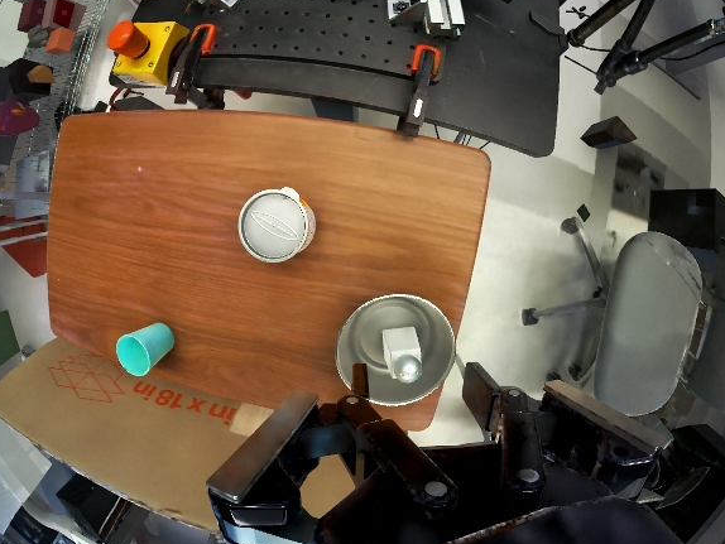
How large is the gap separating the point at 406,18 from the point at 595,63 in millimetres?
1430

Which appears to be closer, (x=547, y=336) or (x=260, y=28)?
(x=260, y=28)

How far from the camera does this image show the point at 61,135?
1.017 feet

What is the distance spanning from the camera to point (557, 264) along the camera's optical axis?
117.1 cm

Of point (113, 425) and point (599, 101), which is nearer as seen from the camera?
point (113, 425)

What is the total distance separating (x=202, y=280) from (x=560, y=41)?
552 mm

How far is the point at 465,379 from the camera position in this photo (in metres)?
0.163

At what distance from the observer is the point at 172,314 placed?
1.158ft

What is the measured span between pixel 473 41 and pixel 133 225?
1.550 feet

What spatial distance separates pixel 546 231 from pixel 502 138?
0.991 m

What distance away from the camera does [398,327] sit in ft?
1.166

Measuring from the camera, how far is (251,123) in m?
0.320

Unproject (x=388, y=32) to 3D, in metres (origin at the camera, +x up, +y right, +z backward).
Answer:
(0.268, 0.031, -0.301)

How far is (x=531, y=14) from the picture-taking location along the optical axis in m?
0.298

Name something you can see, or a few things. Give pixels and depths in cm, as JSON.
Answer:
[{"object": "white block", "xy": [398, 350], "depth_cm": 30.2}, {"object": "clamp", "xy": [214, 101], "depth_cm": 36.1}]

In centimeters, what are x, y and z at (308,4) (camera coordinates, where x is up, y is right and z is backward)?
(31.3, -6.0, -29.3)

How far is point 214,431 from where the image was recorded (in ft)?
1.127

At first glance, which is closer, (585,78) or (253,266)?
(253,266)
